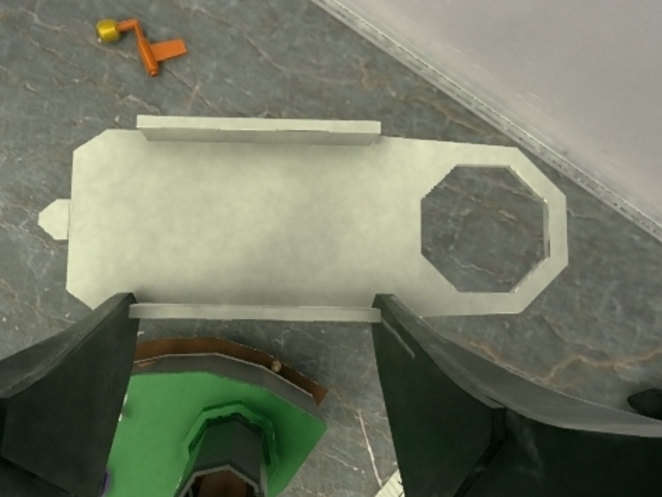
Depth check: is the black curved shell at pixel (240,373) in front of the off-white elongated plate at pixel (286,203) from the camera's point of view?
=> nope
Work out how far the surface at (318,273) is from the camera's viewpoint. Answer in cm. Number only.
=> 15.6
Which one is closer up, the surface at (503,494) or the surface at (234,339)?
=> surface at (503,494)
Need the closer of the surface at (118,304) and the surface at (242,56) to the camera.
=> surface at (118,304)
